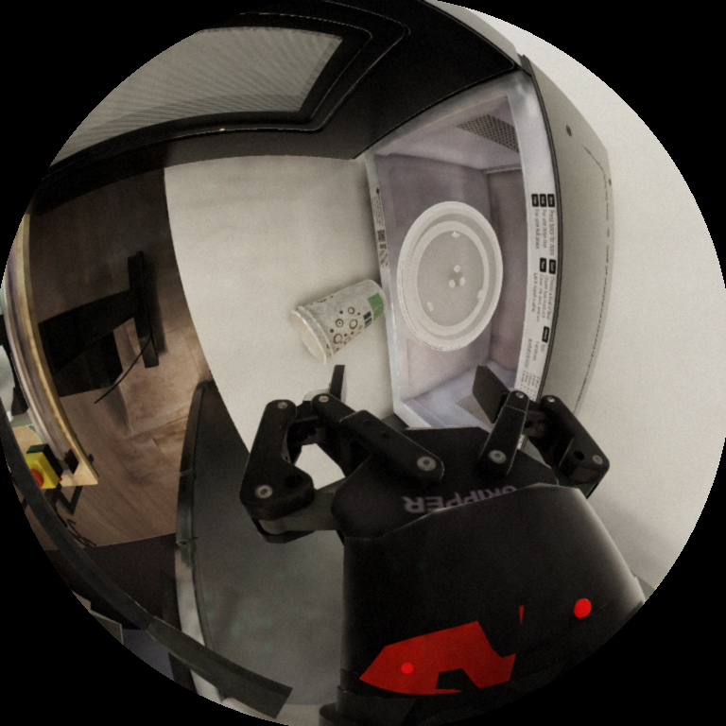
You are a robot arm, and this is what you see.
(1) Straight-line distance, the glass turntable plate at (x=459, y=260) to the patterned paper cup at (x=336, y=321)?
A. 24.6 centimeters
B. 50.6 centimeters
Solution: A.
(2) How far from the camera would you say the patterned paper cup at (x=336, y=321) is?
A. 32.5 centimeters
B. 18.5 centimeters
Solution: A.
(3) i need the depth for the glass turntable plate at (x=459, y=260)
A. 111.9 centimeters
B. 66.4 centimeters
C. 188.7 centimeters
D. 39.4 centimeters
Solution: D.
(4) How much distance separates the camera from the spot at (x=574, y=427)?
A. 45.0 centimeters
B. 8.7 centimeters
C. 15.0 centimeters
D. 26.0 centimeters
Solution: B.
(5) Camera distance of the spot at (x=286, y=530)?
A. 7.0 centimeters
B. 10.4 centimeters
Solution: A.
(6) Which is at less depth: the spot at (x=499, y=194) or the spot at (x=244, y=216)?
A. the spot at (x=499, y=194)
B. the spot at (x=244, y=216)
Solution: B.
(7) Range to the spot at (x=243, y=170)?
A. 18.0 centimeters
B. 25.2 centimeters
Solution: B.
